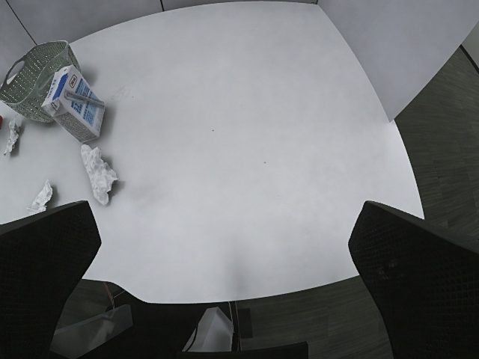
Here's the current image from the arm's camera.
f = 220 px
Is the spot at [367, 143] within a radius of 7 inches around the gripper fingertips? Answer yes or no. No.
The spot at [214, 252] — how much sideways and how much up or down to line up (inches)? 0.8 inches left; 4.5 inches down.
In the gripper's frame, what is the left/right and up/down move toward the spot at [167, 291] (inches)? 3.0 inches left; 6.0 inches down.
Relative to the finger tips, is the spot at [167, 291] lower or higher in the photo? Lower.
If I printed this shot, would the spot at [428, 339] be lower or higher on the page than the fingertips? Lower.
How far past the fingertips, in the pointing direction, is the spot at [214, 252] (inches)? Roughly 5.2 inches.
